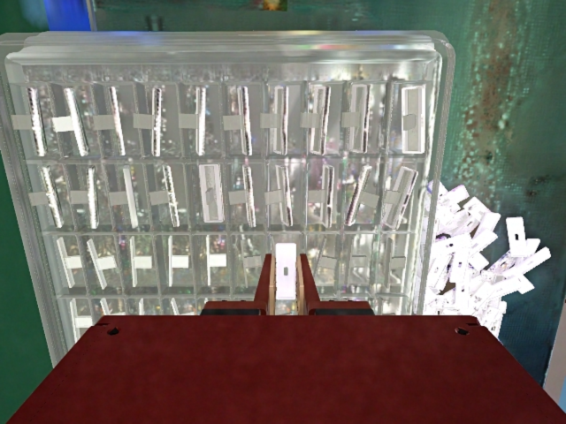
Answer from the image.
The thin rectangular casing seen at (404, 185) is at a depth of 21 cm.
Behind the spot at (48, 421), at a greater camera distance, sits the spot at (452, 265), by 22 cm.
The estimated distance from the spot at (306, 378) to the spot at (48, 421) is 7 cm.
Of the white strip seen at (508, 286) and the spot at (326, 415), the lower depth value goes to the spot at (326, 415).
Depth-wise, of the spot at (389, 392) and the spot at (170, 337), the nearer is the spot at (389, 392).
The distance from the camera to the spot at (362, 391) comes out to 10 cm.
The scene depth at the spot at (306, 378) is 10 cm.
